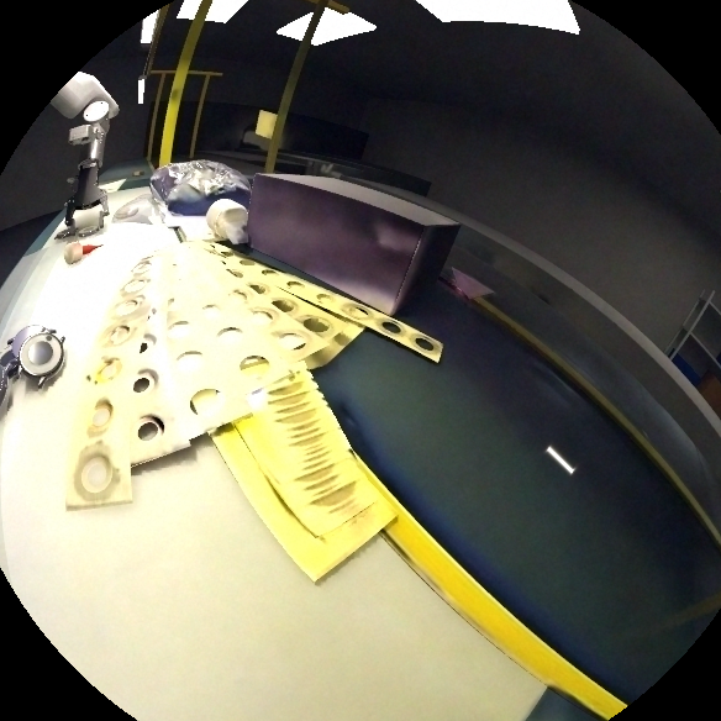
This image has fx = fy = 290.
The scene depth at the dark purple box at pixel column 398, row 262 is 13 inches.
The camera is separated from the point at column 530, row 325 by 20 inches.
In the depth comparison of the point at column 626, row 394 and the point at column 308, row 496, the closer one is the point at column 308, row 496.
The distance from the camera to the point at column 478, row 380 is 12 inches.
Judging by eye, the point at column 87, row 473 is 4 inches from the camera.
Given the point at column 182, row 275 and the point at column 231, row 461, the farther one from the lens is the point at column 182, row 275.
The real-world distance between the dark purple box at pixel column 398, row 262 and the point at column 478, row 380 is approximately 7 inches.
